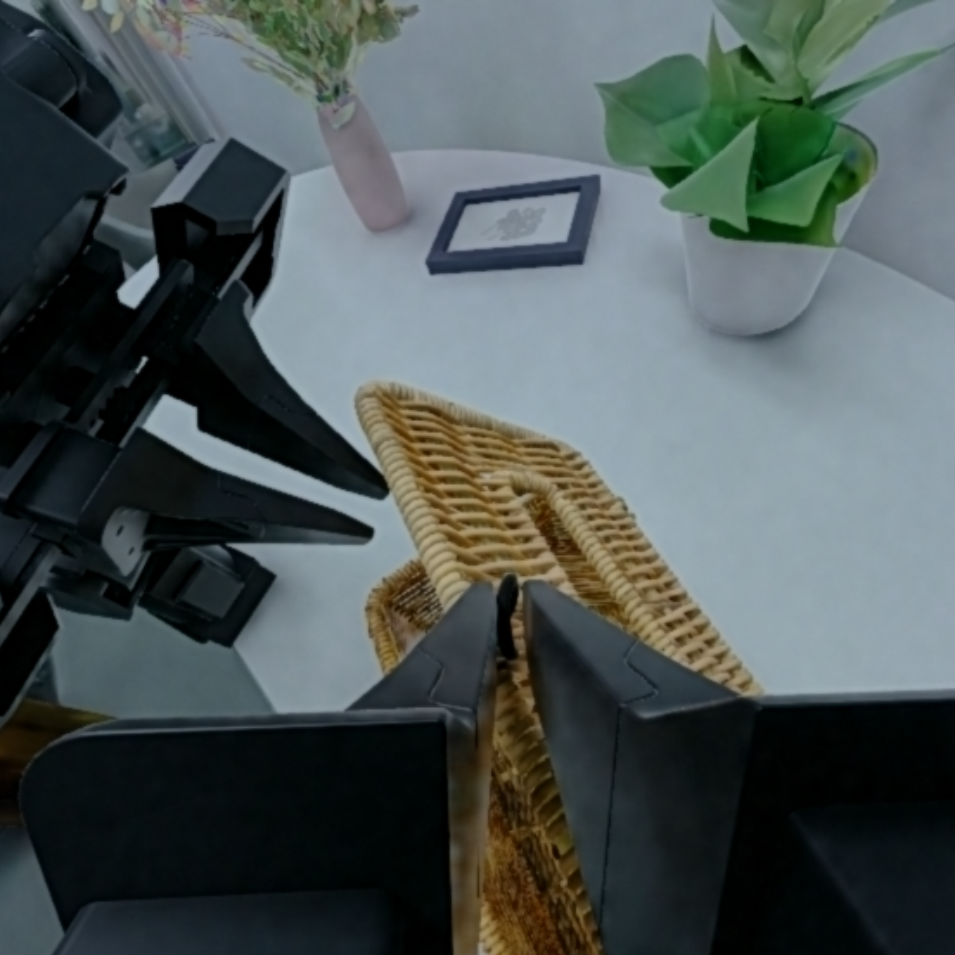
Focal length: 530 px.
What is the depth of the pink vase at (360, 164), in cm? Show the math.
Real size ≈ 5.8 cm
Endpoints: (337, 174), (389, 152)
Size in pixels = sqrt((389 - 337)^2 + (174 - 152)^2) = 56 px
Depth = focal length * real size / size in pixels = 530 * 5.8 / 56 = 54.9 cm
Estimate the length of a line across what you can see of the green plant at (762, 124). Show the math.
Real size ≈ 14.7 cm
Endpoints: (661, 59), (866, 191)
Size in pixels = sqrt((866 - 661)^2 + (191 - 59)^2) = 244 px
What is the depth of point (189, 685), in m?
1.255
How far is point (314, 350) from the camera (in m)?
0.523
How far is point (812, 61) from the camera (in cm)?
28.6
